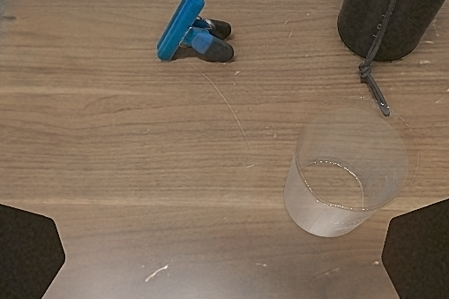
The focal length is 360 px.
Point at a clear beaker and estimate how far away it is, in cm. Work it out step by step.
Position in the image: (374, 150)
Edge pixels: (284, 200), (406, 121)
Apparent size = √((406 - 284)² + (200 - 121)²) = 145 px
True size ≈ 10.2 cm
Distance = focal length × true size / apparent size = 360 × 10.2 / 145 = 25.3 cm
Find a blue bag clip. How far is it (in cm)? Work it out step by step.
Position in the image: (205, 42)
Edge pixels: (168, 23), (230, 25)
Apparent size = √((230 - 168)² + (25 - 23)²) = 62 px
True size ≈ 5.7 cm
Distance = focal length × true size / apparent size = 360 × 5.7 / 62 = 33.1 cm
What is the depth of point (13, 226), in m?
0.065
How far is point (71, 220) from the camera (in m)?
0.303
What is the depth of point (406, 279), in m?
0.071
